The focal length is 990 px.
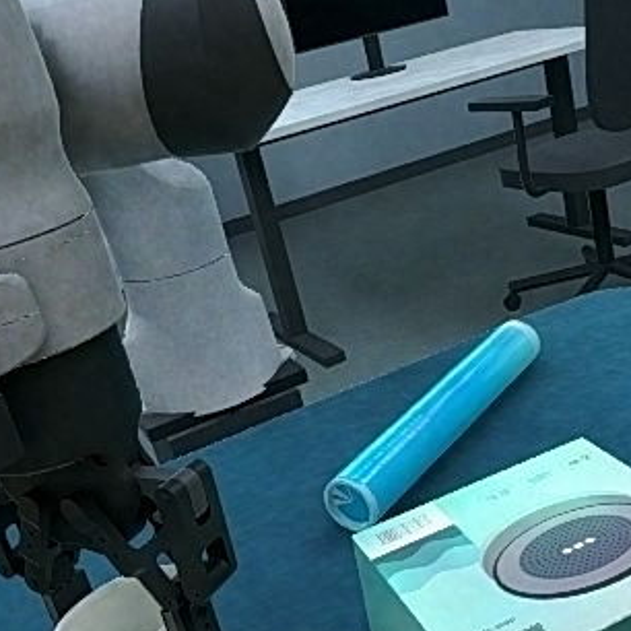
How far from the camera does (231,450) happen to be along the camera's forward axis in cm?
92.4

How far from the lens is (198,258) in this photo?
974mm

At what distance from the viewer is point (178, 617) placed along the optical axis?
0.45m

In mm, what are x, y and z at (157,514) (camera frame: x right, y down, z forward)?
(-66, 84, 424)

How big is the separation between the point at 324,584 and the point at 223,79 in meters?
0.38

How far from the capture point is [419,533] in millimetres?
565

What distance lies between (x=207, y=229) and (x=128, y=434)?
558 millimetres

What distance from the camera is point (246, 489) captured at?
844 millimetres

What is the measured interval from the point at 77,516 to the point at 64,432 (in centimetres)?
4.6

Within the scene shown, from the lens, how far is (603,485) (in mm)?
561

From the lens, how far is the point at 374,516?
71.6 cm

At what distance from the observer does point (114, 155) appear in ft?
1.55

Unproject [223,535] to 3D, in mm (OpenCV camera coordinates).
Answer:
(-40, 97, 440)
